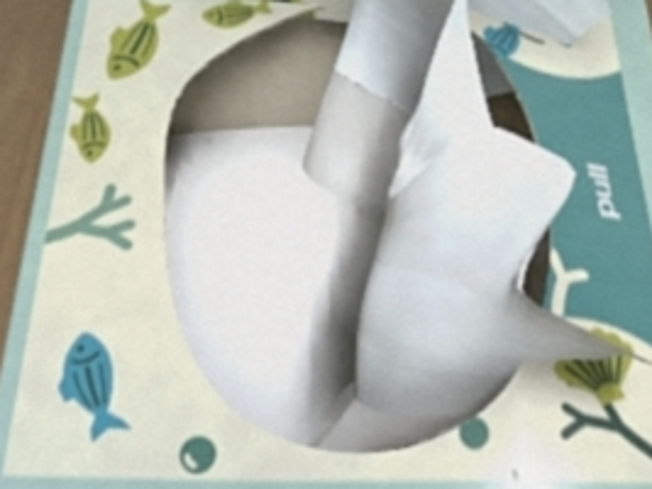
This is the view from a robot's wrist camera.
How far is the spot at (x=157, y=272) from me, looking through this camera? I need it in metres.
0.181 metres.
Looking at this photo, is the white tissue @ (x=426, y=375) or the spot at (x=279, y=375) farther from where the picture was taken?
The spot at (x=279, y=375).
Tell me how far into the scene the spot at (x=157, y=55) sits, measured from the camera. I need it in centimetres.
It's about 21.3 centimetres away.
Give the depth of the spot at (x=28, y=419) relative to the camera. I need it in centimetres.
16.4 centimetres.
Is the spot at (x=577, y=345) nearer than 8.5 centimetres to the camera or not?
nope
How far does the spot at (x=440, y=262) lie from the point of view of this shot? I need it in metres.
Somewhere near 0.145 metres.
